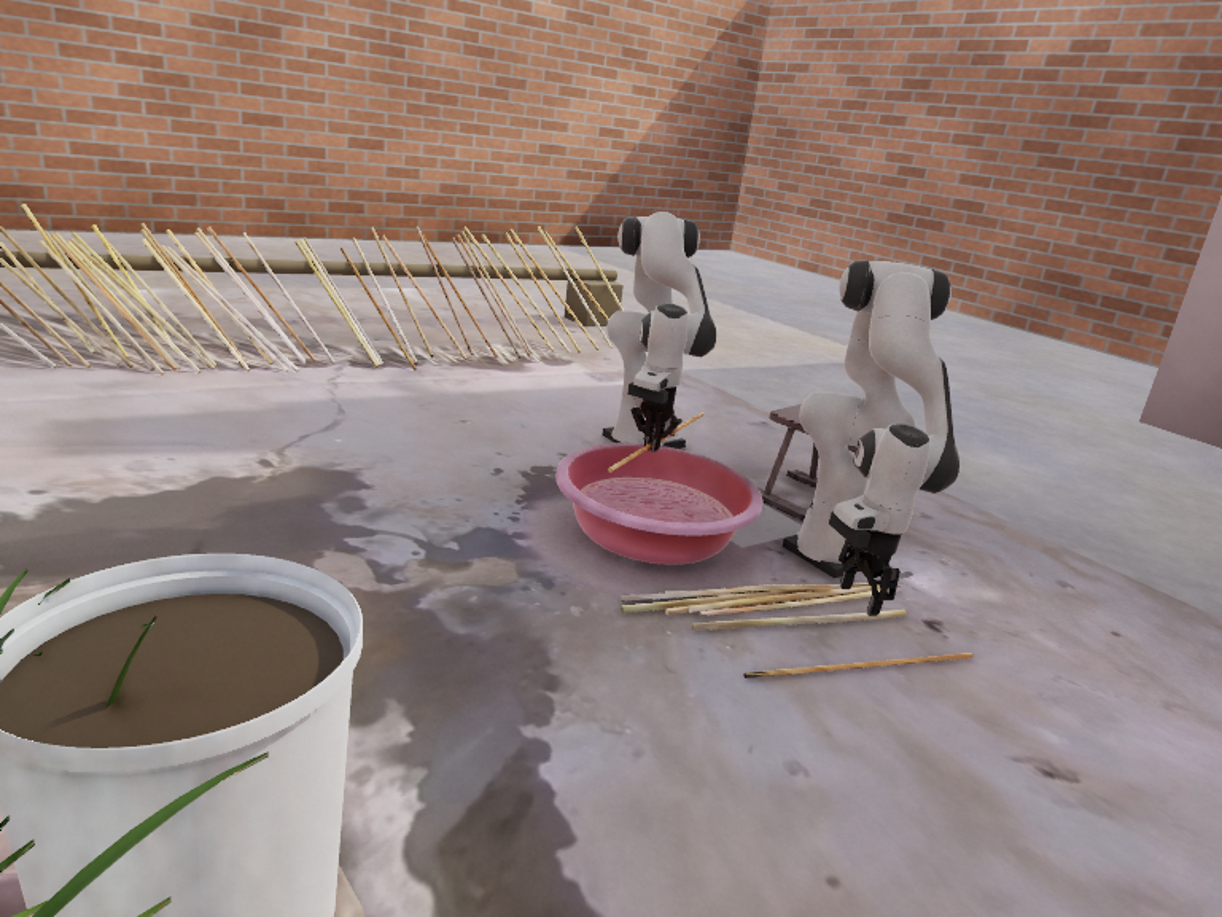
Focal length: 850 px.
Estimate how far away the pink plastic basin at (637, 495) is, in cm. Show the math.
True size: about 44.4 cm
Opposite edges: (563, 494), (758, 515)
Apparent size = sqrt((758 - 563)^2 + (515 - 494)^2) = 196 px
Distance from the camera = focal length * true size / apparent size = 850 * 44.4 / 196 = 192.6 cm
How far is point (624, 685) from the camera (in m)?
1.500
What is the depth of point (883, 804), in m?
1.299
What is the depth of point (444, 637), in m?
1.570
